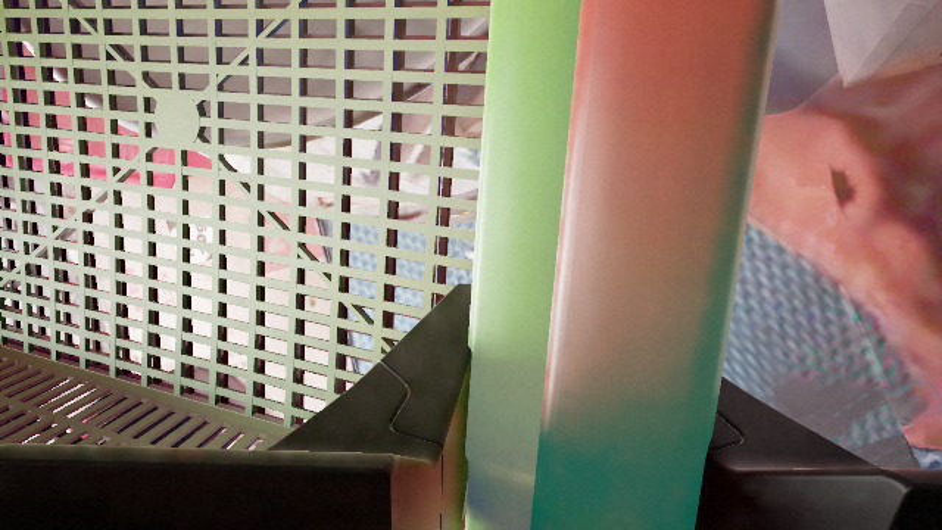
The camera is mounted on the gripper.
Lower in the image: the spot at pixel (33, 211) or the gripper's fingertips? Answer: the gripper's fingertips
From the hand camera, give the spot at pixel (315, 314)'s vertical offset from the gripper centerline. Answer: down 4.2 cm
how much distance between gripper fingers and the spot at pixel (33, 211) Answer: approx. 22.4 cm
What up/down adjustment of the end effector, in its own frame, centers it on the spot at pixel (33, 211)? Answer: down 3.4 cm
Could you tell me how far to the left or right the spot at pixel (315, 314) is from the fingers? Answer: left 5.4 cm
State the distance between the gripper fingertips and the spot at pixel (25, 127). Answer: approx. 21.1 cm
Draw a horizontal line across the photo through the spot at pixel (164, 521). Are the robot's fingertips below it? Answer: no
